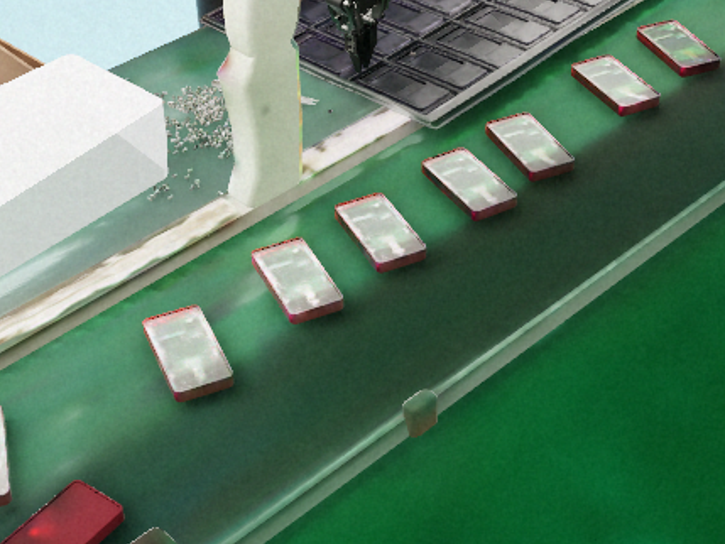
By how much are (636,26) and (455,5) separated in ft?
0.822

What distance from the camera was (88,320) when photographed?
1366mm

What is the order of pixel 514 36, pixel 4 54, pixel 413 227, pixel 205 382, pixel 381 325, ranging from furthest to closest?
pixel 4 54, pixel 514 36, pixel 413 227, pixel 381 325, pixel 205 382

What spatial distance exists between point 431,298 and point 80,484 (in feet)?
1.369

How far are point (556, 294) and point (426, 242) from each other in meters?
0.162

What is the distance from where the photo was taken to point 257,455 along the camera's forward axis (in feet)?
3.985

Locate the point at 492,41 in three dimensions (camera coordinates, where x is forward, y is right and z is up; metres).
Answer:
(1.746, 0.172, 0.306)

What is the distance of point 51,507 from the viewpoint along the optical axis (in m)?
1.152

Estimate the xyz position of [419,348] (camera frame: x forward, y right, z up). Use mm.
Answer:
(1321, 58, -77)

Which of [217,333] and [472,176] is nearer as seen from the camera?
[217,333]

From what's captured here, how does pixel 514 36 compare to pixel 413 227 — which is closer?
pixel 413 227

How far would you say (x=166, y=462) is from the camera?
121.1 centimetres

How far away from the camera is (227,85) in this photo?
1.397 m

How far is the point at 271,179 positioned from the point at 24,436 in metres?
0.407

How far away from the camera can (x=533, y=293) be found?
138.4 cm

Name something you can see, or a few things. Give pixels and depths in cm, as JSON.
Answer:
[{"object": "red rectangular block", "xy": [76, 524], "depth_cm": 113.7}, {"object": "white post", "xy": [266, 164], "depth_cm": 145.0}]

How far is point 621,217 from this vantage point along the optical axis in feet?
4.863

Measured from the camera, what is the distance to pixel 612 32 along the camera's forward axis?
5.916 ft
